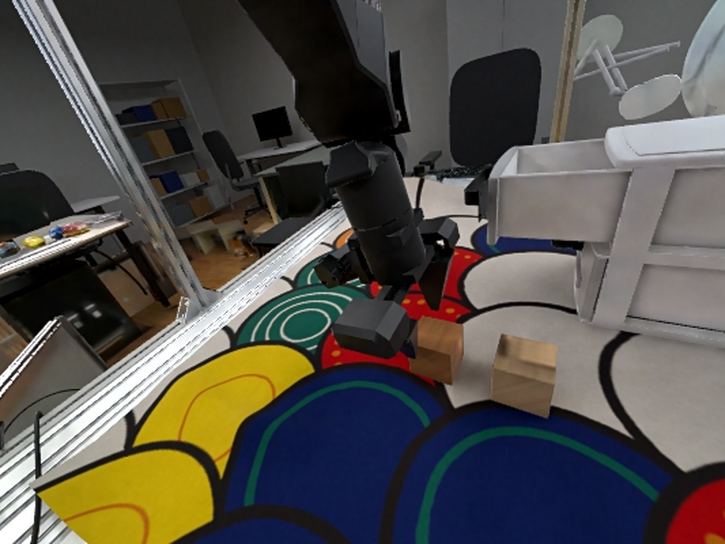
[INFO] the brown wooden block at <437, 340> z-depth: 321 mm
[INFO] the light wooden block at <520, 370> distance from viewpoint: 272 mm
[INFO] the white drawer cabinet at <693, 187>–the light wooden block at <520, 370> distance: 225 mm
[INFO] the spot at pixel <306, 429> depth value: 305 mm
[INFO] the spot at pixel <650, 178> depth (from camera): 270 mm
